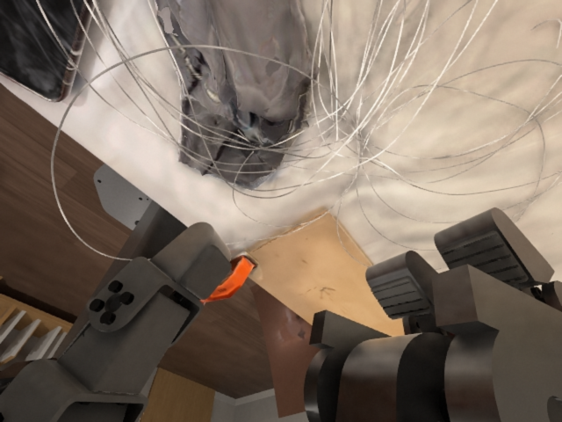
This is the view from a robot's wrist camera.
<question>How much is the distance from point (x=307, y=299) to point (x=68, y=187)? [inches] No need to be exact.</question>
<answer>63 inches.</answer>
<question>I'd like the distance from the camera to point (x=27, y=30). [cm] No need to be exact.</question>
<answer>18 centimetres.</answer>
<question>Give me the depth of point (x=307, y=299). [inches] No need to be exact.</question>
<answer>16 inches.</answer>
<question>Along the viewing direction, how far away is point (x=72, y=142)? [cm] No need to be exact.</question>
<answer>128 centimetres.</answer>
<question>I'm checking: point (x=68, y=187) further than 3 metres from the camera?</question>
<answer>Nope.</answer>
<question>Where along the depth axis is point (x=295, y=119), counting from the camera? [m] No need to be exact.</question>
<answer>0.21 metres.</answer>
